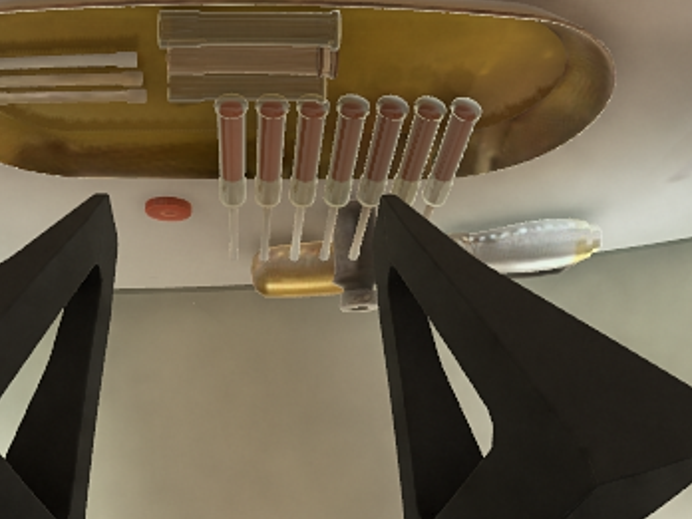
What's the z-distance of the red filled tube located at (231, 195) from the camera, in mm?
183 mm.

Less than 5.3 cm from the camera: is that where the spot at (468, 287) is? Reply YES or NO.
NO.

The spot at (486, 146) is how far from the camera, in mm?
198 mm.

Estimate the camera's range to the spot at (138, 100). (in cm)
14.9 cm.

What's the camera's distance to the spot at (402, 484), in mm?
102 mm.

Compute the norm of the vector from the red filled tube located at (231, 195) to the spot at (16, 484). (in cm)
13.2 cm.

